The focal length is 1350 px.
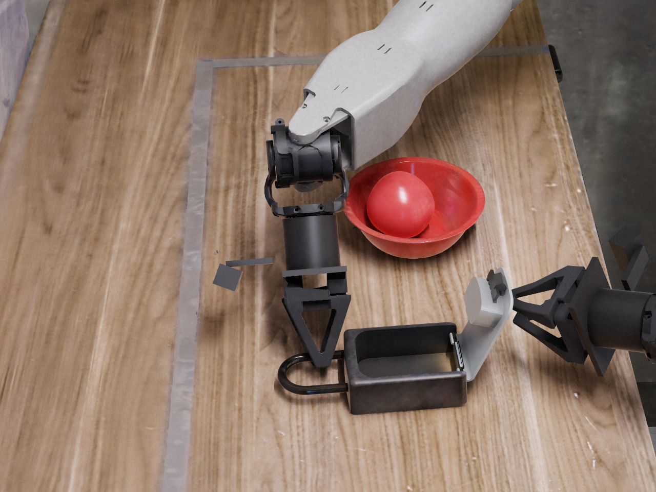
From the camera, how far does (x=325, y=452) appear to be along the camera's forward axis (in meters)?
1.317

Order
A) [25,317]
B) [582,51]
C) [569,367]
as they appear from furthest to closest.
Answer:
[582,51] → [25,317] → [569,367]

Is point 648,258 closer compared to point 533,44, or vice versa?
point 648,258

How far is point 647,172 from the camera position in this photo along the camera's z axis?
2290 mm

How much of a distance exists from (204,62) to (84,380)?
0.638 m

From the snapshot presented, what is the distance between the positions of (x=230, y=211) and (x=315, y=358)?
1.032 feet

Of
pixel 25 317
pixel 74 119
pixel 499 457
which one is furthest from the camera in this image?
pixel 74 119

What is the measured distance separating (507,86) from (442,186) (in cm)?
29.0

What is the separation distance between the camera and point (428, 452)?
4.305 feet

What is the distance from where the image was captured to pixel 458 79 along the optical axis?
1.841 metres

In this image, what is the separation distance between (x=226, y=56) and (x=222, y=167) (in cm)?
27.2

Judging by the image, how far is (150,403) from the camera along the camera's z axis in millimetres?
1378

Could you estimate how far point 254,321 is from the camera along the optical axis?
1.471m

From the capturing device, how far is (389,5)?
2010mm

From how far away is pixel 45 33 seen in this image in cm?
198.1

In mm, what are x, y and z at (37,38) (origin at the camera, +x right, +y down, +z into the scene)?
(-426, -304, 1971)

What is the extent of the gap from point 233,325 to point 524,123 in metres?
0.520

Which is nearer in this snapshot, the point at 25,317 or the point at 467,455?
the point at 467,455

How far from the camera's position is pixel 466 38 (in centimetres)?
147.1

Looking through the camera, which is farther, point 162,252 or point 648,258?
point 162,252

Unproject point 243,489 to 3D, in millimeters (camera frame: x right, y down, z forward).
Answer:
(-81, 232, 1284)

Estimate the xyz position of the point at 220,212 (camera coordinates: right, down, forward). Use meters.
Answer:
(-0.130, -0.041, 1.626)

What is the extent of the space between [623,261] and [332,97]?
339 millimetres
